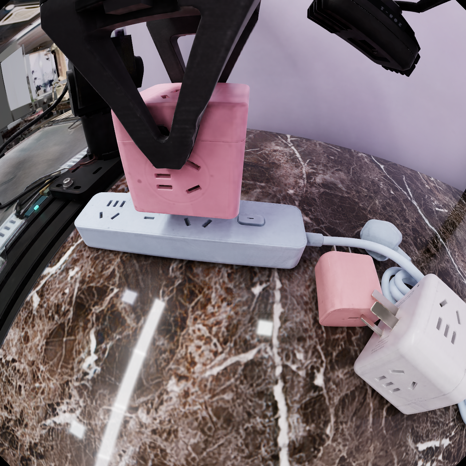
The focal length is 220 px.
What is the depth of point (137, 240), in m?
0.143
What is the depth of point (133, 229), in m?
0.139
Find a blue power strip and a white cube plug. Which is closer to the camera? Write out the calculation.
Blue power strip: pixel (107, 221), depth: about 14.4 cm
White cube plug: pixel (413, 376), depth: about 6.3 cm
Compare the depths: 6.3 < 14.4
Closer to the camera: white cube plug
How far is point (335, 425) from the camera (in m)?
0.081
